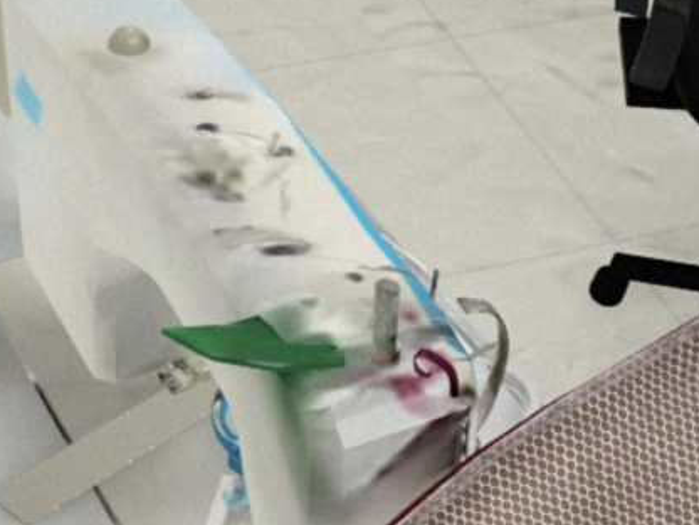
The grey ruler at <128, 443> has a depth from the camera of 107.3cm.
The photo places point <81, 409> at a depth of 109.9cm.
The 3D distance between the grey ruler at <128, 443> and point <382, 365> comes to 31.1cm.
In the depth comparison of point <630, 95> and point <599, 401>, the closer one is point <599, 401>.
